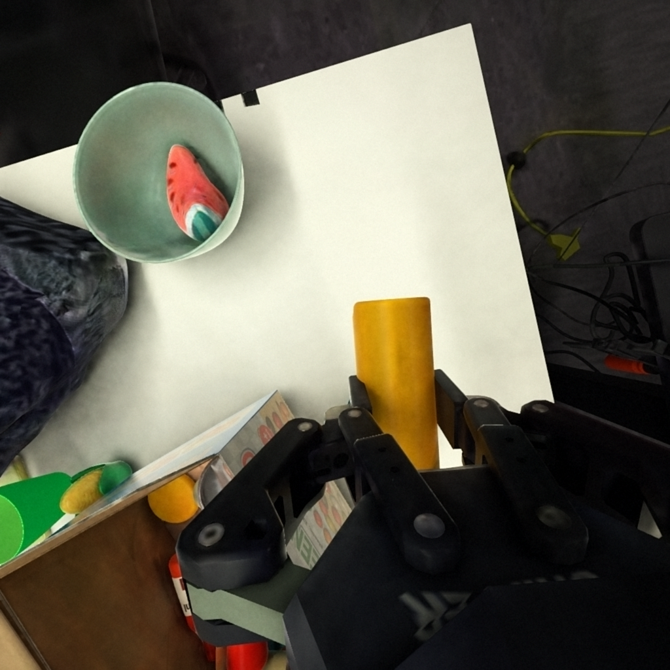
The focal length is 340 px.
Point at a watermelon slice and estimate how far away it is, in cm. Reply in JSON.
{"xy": [206, 216], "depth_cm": 30.6}
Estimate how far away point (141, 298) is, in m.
0.416
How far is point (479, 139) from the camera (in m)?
0.370
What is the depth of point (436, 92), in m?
0.374
